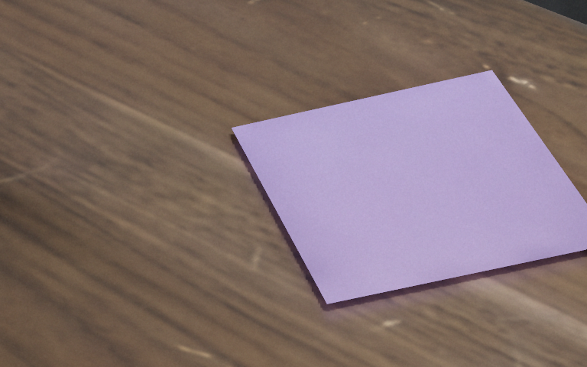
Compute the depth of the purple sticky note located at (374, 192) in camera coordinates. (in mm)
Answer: 535
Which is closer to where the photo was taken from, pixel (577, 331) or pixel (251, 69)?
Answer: pixel (577, 331)
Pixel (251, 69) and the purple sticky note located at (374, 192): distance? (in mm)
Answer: 67
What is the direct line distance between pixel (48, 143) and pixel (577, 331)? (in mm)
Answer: 153
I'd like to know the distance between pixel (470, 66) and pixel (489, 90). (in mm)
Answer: 16
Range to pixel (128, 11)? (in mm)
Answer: 609
